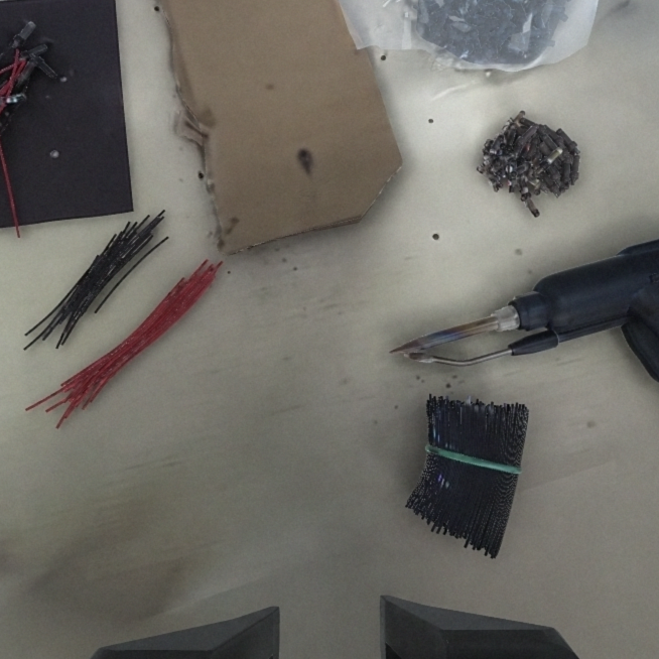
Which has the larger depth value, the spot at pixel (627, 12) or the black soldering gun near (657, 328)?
spot at pixel (627, 12)
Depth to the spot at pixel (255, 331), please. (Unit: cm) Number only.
28.6
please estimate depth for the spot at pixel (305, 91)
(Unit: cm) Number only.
30.0
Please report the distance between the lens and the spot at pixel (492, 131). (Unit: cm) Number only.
31.0
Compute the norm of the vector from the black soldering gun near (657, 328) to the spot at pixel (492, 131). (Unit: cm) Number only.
14.7
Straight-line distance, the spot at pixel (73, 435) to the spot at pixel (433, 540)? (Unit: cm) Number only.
19.9
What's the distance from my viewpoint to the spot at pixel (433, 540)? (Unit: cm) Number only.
27.0
